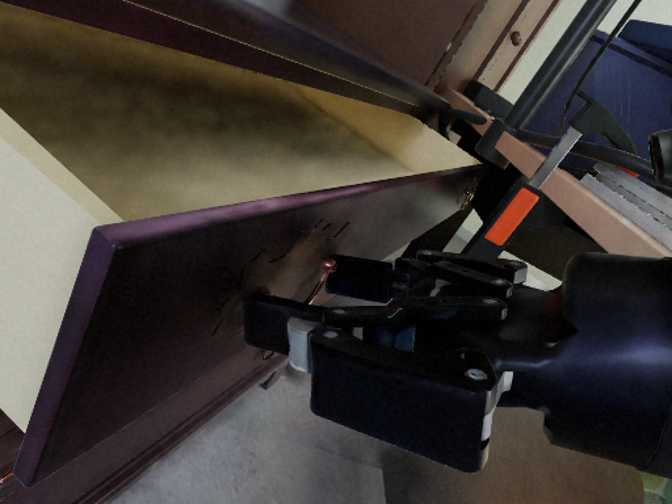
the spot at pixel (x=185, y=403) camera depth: 712 mm
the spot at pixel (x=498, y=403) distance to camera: 144 mm
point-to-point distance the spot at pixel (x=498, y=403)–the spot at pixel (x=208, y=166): 317 mm
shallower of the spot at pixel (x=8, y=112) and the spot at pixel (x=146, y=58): the spot at pixel (x=8, y=112)
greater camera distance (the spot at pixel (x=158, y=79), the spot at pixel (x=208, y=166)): the spot at pixel (x=158, y=79)
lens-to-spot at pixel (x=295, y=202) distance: 178 mm
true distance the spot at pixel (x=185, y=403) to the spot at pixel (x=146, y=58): 492 mm
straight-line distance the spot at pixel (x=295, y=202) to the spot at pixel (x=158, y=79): 414 mm
